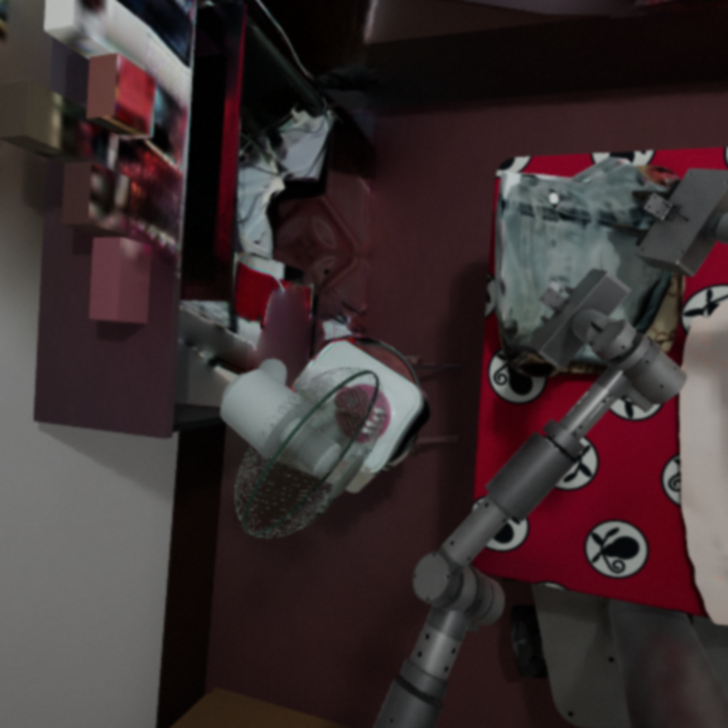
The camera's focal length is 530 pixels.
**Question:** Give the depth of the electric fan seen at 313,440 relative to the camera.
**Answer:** 84.1 cm.

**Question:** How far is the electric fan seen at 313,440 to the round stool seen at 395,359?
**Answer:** 44.7 cm.

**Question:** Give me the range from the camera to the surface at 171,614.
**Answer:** 176.1 cm.

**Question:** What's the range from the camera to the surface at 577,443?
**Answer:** 60.4 cm.

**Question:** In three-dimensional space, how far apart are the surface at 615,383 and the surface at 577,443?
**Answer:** 8.2 cm.

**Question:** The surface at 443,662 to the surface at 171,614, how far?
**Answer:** 140.7 cm.

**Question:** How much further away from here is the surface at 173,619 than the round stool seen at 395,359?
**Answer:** 53.0 cm.

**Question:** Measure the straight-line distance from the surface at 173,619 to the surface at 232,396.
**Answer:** 121.1 cm.

